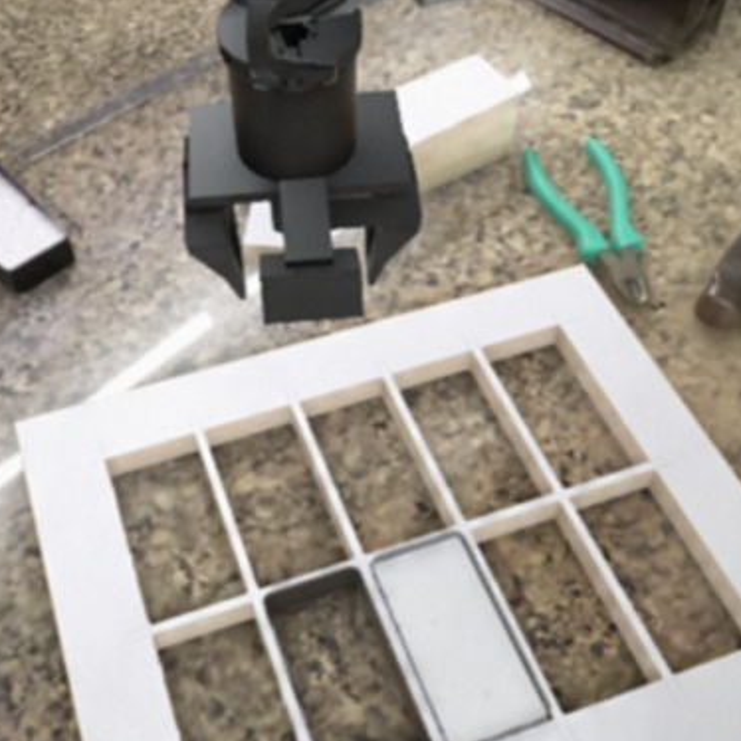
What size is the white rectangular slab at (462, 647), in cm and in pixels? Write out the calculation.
Real span ≈ 9.9 cm
Endpoints: (419, 549), (500, 732)
Apparent span = √((500 - 419)² + (732 - 549)²) = 200 px
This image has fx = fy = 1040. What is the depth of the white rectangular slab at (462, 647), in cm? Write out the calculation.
Distance = focal length × real span / apparent span = 1040 × 9.9 / 200 = 51.5 cm
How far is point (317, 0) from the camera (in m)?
0.397
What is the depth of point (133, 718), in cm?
48.9
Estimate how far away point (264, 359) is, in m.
0.620
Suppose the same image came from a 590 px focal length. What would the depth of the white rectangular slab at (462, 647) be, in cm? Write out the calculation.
Distance = focal length × real span / apparent span = 590 × 9.9 / 200 = 29.2 cm
